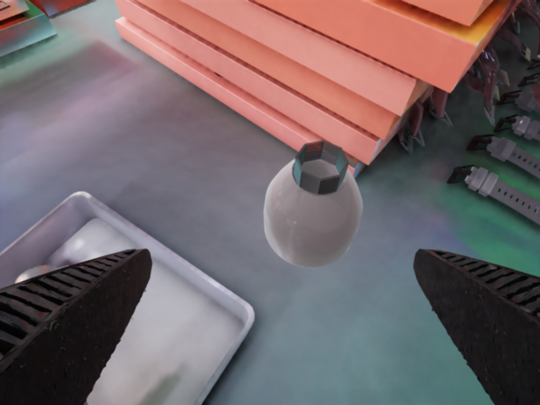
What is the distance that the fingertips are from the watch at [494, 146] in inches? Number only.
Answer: 9.7
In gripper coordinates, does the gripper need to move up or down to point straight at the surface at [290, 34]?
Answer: up
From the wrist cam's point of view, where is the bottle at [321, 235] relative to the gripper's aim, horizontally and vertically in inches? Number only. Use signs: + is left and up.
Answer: [-1.0, -1.0]
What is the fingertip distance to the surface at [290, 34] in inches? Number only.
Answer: 5.7
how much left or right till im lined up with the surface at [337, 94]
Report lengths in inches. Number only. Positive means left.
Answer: -1.7
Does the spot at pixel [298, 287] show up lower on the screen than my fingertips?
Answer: yes
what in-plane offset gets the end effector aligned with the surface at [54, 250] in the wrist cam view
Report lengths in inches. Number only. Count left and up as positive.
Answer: [6.3, -2.1]
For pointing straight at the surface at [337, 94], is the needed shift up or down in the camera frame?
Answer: up
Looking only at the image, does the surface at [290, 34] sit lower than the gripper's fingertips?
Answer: no
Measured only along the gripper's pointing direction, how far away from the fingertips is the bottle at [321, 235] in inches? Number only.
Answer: 1.9
